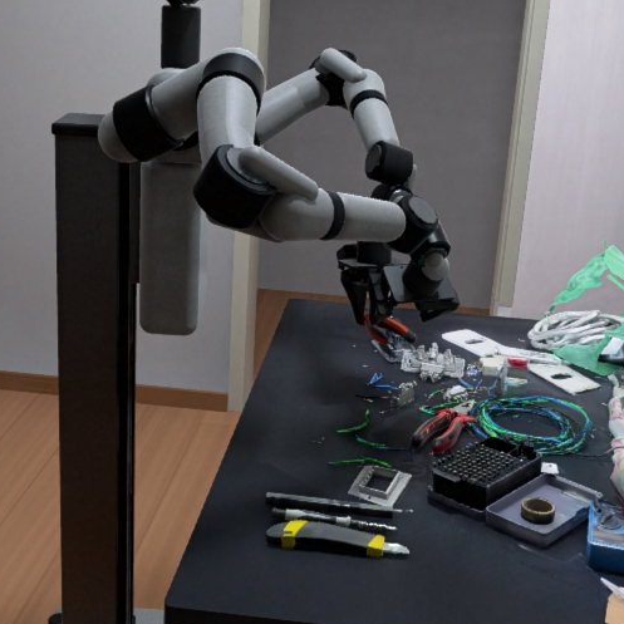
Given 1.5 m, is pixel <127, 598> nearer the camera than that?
No

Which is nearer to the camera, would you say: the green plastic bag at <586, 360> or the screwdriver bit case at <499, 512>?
The screwdriver bit case

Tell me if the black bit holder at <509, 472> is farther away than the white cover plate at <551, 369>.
No

